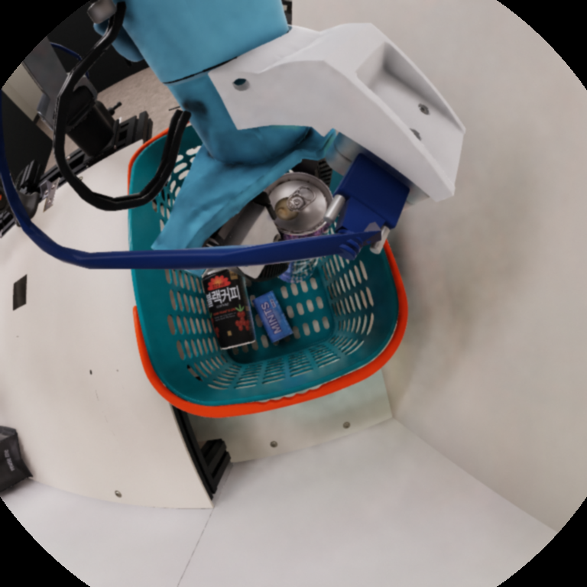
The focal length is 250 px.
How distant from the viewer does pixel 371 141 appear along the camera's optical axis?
0.064 m

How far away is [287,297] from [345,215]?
0.360 meters

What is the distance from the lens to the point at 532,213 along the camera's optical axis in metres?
0.083

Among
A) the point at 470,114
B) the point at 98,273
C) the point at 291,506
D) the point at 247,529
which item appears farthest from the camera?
the point at 98,273

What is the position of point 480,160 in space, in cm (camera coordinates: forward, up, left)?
(10.6, 8.2, -11.6)

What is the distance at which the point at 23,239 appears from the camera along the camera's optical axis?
29.0 centimetres

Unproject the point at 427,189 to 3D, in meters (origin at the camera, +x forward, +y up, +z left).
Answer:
(0.070, 0.035, -0.046)

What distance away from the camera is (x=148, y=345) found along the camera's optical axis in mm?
211

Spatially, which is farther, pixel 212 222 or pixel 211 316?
pixel 211 316

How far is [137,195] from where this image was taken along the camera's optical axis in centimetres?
8.3

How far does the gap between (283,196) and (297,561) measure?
0.317 meters

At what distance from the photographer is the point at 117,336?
0.878ft

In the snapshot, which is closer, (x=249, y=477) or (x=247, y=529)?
(x=247, y=529)

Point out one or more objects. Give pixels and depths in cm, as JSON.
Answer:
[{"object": "teal basket", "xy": [148, 325], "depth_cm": 21.8}]

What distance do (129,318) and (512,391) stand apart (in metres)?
0.405

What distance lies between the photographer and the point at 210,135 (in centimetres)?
8.8

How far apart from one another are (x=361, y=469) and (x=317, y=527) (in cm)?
11.5

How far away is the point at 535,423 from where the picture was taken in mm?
91
